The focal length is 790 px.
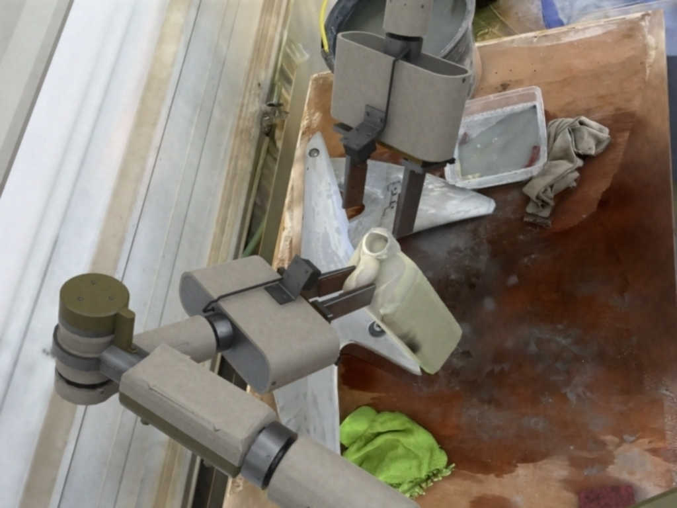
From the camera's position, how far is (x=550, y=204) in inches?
51.21

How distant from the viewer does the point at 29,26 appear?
1.170 m

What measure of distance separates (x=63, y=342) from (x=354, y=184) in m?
0.355

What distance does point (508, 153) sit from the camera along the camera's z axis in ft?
4.539

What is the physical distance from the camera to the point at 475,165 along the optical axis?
1.401 metres

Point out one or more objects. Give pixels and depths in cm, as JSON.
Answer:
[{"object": "grey wiping rag", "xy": [561, 171], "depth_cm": 130.8}, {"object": "plastic jug", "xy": [432, 327], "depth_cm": 91.6}, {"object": "water tub", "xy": [490, 151], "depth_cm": 140.1}]

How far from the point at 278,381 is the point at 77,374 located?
0.172m

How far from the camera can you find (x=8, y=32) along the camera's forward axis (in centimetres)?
114.6

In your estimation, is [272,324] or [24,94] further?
[24,94]

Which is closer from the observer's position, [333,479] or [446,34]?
[333,479]

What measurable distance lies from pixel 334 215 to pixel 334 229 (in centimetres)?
2.6

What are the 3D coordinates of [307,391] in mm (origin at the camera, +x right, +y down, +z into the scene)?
(-51, 221, 1279)

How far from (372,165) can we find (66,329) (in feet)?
3.074

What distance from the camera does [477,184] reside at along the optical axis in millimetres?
1372

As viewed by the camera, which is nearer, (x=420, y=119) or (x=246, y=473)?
(x=246, y=473)

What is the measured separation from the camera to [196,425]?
56.7 centimetres

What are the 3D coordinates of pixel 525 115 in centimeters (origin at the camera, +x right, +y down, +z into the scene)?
(33.3, -24.6, 140.6)

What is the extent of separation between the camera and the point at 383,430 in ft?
3.998
